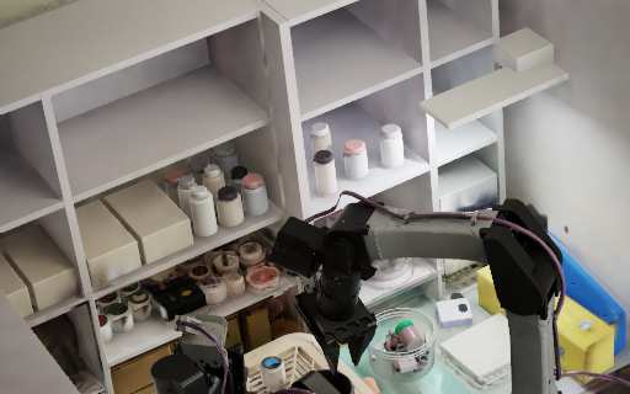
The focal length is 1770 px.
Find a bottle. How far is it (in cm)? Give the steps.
Position in the image: (233, 212)
Endpoints: (226, 185), (232, 226)
Apparent span = √((232 − 226)² + (226 − 185)²) = 41 px
Real span ≈ 6.2 cm
Depth = focal length × real span ÷ apparent span = 1770 × 6.2 ÷ 41 = 267.7 cm
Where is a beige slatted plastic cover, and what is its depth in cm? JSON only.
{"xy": [309, 340], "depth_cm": 273.8}
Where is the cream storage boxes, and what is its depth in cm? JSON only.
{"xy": [108, 251], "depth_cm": 258.4}
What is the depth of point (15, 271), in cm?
259.6
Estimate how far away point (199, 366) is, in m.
2.389
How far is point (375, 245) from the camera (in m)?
2.356
